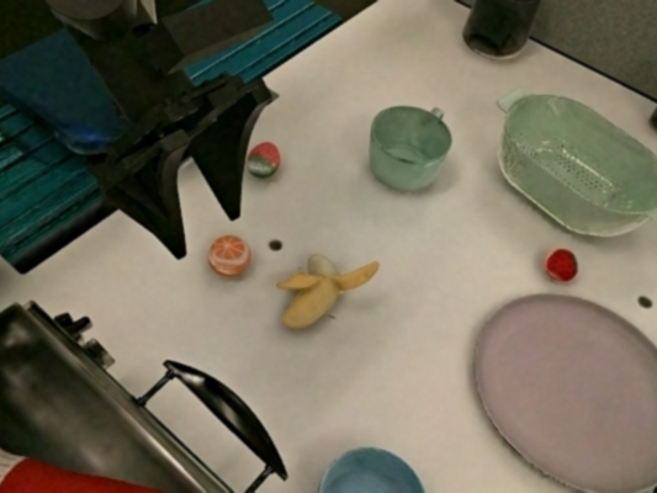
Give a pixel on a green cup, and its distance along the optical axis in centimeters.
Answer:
(393, 158), 88.8 centimeters

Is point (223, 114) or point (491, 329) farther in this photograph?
point (491, 329)

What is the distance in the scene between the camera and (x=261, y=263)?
841 mm

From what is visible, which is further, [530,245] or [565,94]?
[565,94]

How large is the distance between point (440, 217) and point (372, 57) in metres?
0.394

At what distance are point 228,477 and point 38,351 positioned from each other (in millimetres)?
267

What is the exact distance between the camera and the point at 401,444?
71.6 centimetres

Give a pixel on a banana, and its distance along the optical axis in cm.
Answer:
(328, 281), 77.7 cm

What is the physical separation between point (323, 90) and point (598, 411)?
669 millimetres

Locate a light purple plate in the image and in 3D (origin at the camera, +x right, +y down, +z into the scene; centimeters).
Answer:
(589, 428), at (32.0, 22.3, 75.7)

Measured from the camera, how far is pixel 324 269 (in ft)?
2.578

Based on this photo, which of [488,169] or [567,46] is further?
[567,46]

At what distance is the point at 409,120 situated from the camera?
0.975 metres

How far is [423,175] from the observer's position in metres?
0.916

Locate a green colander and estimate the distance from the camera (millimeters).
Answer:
[518, 104], 978 millimeters

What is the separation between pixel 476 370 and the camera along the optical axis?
76.9 cm

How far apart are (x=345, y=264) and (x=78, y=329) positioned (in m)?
0.397

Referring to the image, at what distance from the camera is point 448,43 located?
1.212 metres

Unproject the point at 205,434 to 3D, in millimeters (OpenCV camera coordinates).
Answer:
(-142, 216, 690)

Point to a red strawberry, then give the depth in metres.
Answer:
(565, 259), 0.867 metres

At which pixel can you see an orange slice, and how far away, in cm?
[229,261], 79.1 cm

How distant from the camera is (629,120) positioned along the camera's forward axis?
44.83 inches

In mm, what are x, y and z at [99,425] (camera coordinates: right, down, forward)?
(-184, 144, 478)
